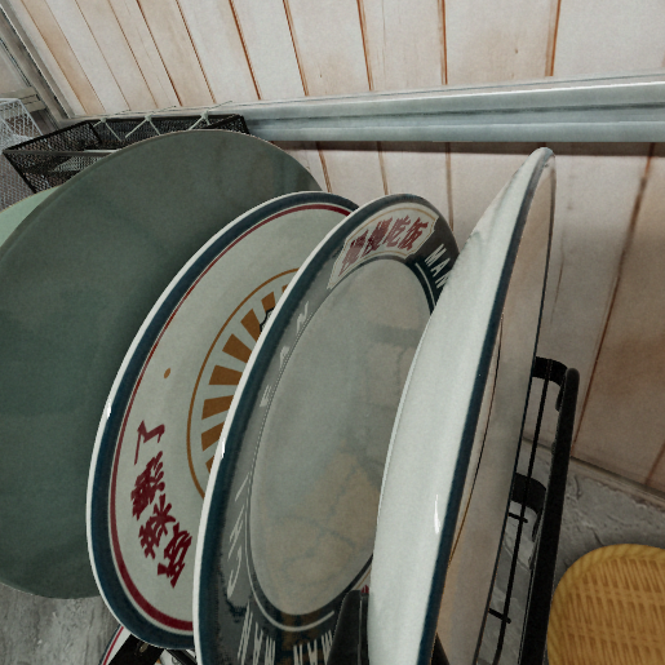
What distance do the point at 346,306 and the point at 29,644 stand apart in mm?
533

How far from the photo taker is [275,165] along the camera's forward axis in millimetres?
184

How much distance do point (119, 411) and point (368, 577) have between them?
0.480 ft

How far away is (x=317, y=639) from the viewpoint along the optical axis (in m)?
0.15

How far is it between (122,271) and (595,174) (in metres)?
0.30

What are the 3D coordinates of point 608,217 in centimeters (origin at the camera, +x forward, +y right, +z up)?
(25.9, 20.8, 8.8)

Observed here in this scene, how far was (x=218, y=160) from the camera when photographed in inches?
6.12

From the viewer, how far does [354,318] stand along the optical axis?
0.503 ft

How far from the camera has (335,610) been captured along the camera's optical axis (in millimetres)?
170

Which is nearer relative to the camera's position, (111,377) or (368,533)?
(111,377)

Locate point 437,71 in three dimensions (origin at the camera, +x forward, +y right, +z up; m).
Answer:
(0.264, 0.081, 0.202)

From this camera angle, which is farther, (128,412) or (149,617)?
(149,617)

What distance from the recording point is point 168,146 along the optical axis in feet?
0.46

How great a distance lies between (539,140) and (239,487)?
9.45 inches

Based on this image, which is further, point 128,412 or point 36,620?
point 36,620

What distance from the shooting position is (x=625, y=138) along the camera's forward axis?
18.2 cm

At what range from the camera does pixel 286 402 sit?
4.97 inches
